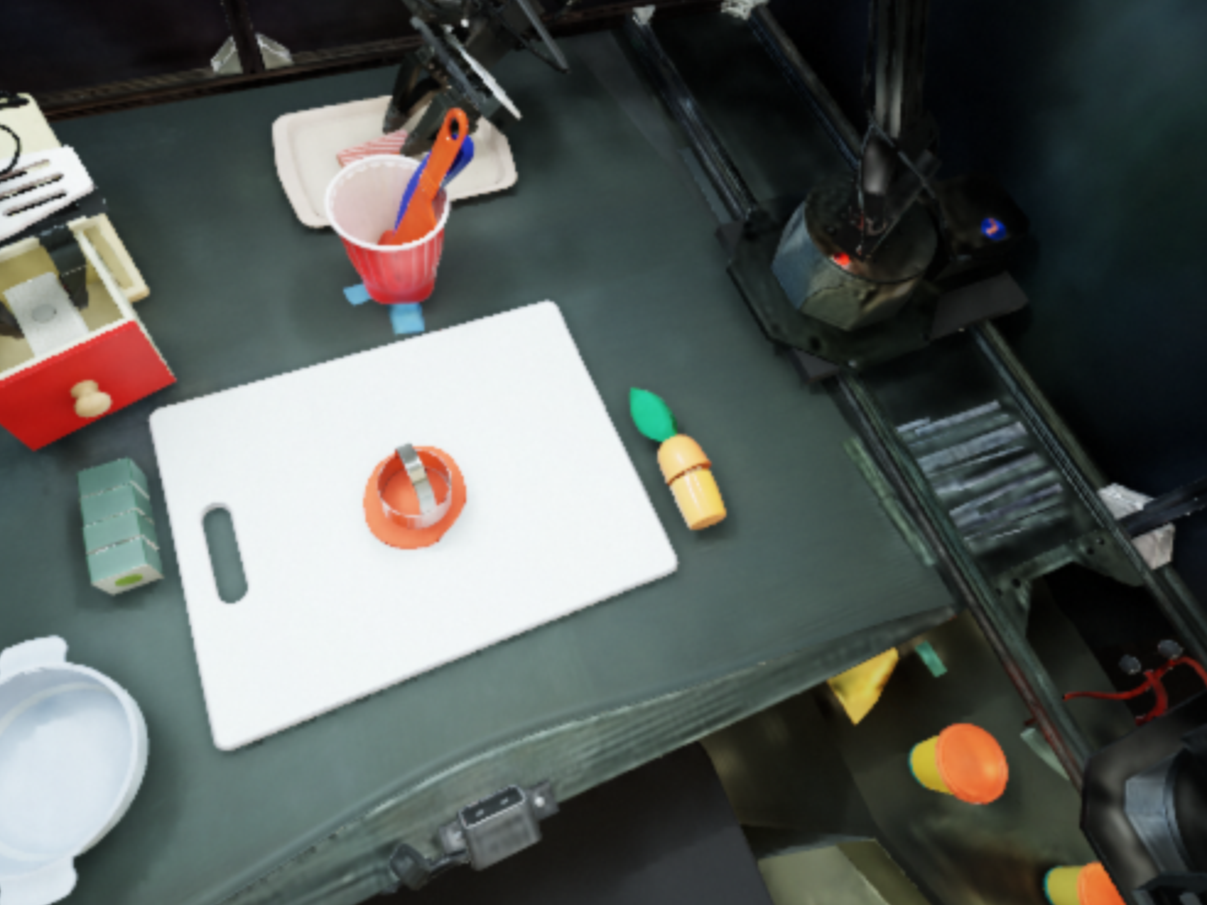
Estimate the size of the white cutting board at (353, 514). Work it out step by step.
Actual span: about 36.1 cm
Edge pixels: (184, 583), (608, 413)
Apparent span = sqrt((608 - 184)^2 + (583 - 413)^2) = 457 px
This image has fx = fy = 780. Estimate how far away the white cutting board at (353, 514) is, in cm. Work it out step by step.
Distance = focal length * actual span / apparent span = 780 * 36.1 / 457 = 61.6 cm
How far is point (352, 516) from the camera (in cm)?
62.1
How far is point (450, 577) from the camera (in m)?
0.609
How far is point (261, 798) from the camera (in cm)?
53.2
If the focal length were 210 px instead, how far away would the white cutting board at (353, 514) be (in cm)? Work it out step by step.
Distance = focal length * actual span / apparent span = 210 * 36.1 / 457 = 16.6 cm
